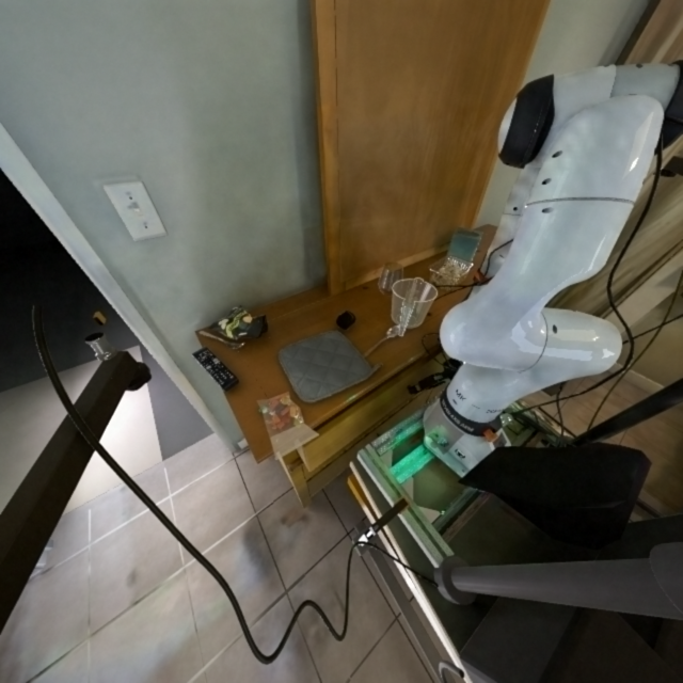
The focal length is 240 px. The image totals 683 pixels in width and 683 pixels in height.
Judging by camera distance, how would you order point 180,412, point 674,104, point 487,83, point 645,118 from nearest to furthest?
1. point 645,118
2. point 674,104
3. point 487,83
4. point 180,412

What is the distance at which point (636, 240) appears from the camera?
1.468m

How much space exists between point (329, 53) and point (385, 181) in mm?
325

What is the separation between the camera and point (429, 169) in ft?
2.785

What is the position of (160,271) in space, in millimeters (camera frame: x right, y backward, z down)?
(-469, -611, -181)

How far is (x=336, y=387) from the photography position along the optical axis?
23.54 inches

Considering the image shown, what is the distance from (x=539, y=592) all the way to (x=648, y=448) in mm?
2075

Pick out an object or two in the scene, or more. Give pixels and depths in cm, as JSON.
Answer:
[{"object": "translucent plastic measuring jug", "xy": [404, 304], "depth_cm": 68.6}, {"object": "gray quilted mat", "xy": [312, 376], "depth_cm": 62.0}, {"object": "black remote control", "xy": [217, 369], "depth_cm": 60.7}, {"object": "black snack bag", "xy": [243, 324], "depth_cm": 67.5}]

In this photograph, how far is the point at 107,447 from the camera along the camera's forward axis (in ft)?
4.307

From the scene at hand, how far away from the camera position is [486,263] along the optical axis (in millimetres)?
594

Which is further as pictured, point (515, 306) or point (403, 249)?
point (403, 249)

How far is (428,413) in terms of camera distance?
0.630 metres

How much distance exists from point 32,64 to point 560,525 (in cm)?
120.4

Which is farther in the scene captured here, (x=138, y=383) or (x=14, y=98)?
(x=14, y=98)

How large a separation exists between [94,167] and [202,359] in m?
0.433

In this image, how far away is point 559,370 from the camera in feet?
1.179

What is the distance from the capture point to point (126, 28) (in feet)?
1.261

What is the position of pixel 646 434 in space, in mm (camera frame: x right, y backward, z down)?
(1936, -1497, 593)
